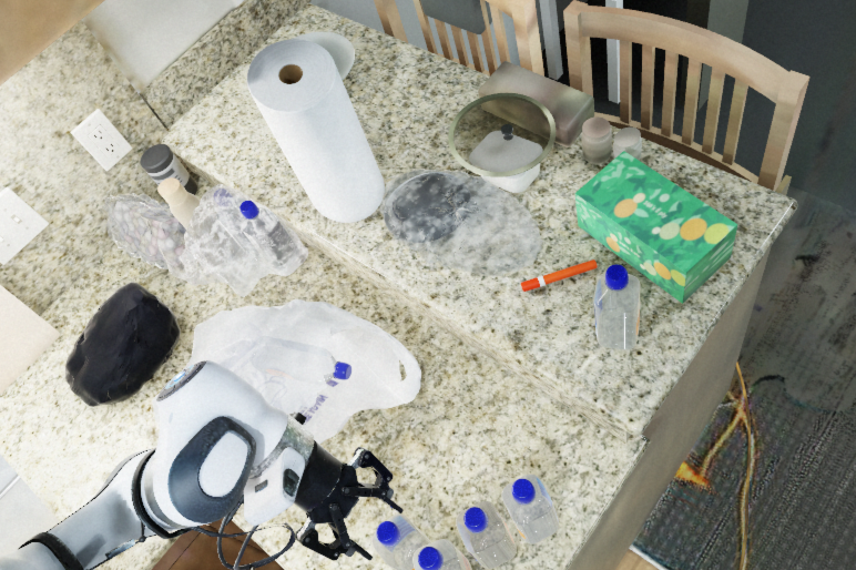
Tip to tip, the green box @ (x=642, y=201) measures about 24.2 cm.
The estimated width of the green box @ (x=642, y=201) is 14.5 cm.
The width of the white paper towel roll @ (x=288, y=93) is 13.9 cm.
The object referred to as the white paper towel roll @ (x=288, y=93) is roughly 33.7 cm long.
